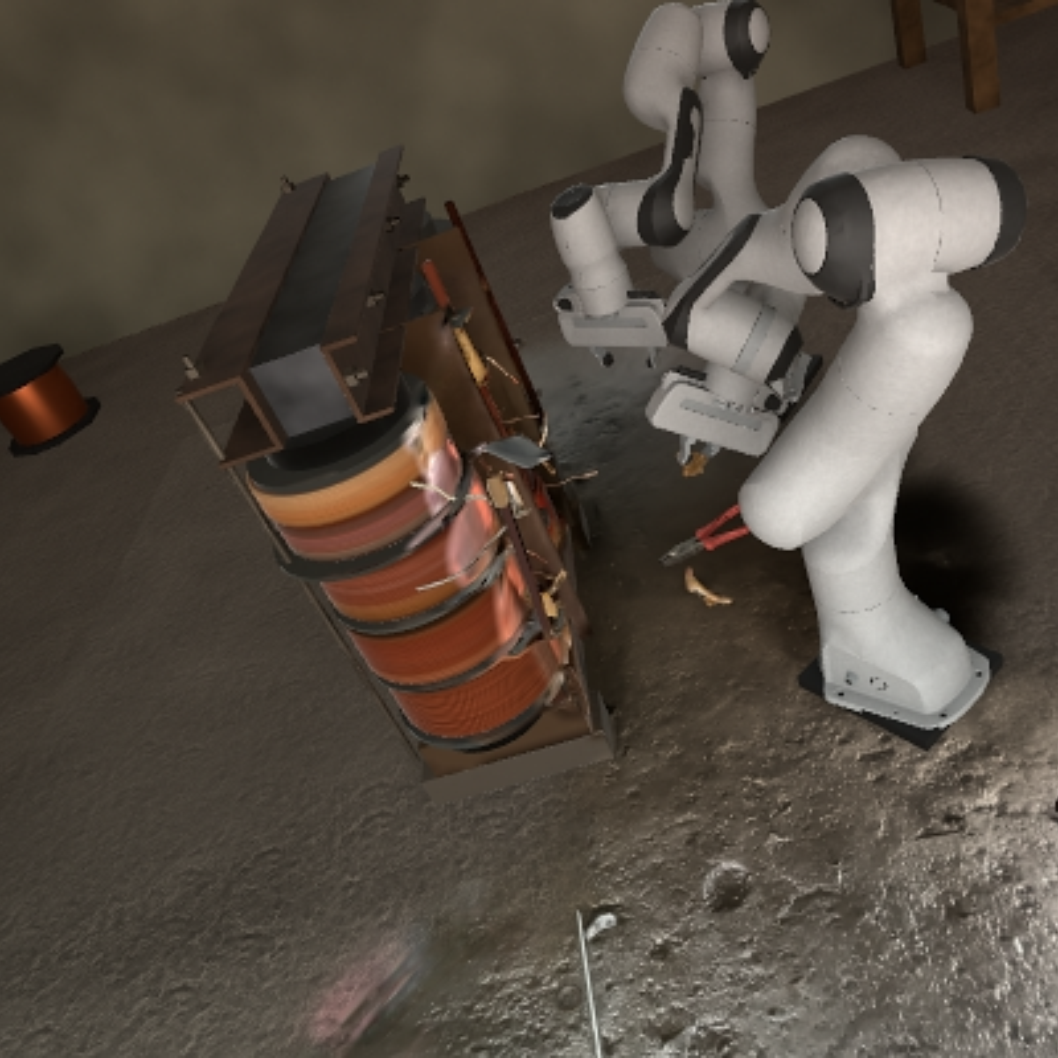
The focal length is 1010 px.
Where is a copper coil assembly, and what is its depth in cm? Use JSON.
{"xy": [376, 443], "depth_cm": 107.3}
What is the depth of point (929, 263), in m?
0.922
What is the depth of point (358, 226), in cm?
128.3
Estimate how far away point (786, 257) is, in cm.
109.4
